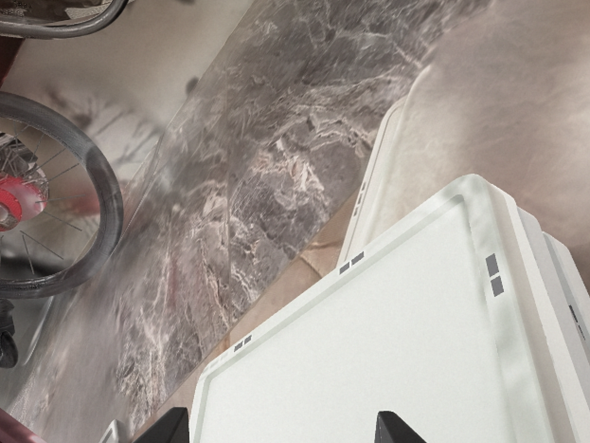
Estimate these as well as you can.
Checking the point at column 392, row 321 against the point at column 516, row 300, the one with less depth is the point at column 516, row 300.
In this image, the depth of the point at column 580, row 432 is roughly 21.6 centimetres.
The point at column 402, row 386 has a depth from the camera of 27.3 centimetres.
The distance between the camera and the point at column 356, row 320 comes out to 32.9 centimetres.
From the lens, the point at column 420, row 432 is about 25.0 centimetres away.
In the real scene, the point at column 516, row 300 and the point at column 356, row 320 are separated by 10.9 centimetres, point to point.
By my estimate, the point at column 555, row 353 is 24.2 centimetres from the camera.
